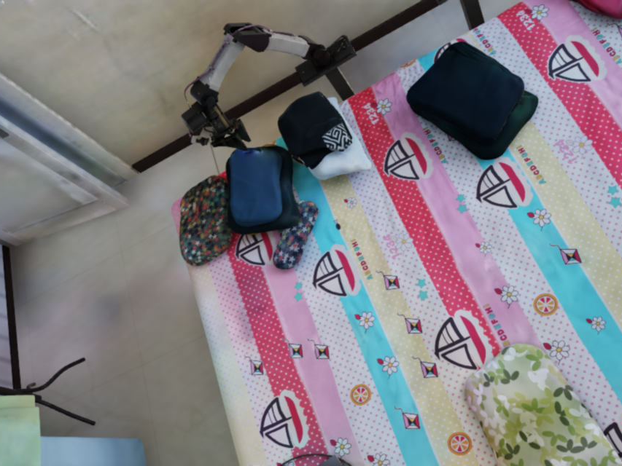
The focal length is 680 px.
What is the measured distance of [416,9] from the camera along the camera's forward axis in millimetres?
3054

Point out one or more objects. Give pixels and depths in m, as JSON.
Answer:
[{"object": "folded blue jeans", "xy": [245, 202], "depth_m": 2.328}, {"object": "dark floral garment", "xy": [287, 253], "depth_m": 2.268}, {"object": "folded dark cardigan", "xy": [445, 81], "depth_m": 2.145}, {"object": "flowered blouse", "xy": [196, 221], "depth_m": 2.462}]

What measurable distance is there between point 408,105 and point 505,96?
362mm

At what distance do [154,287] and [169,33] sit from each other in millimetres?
1141

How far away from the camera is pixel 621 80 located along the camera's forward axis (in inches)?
81.63

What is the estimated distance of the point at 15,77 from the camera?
2720mm

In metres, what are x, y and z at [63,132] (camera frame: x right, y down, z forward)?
(-1.109, -0.450, 3.032)

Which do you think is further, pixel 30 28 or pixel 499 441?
pixel 30 28

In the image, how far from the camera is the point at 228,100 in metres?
3.20

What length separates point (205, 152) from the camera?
331.2 centimetres

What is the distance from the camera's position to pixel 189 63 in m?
2.94

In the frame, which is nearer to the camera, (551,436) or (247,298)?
(551,436)

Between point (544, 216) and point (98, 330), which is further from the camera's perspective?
point (98, 330)

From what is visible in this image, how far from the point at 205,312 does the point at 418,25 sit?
5.409 feet

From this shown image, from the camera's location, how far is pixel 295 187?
7.863ft

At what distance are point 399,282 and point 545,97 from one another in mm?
735

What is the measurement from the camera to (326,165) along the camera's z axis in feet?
7.37

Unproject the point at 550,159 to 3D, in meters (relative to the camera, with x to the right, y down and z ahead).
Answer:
(0.717, -0.222, 2.063)
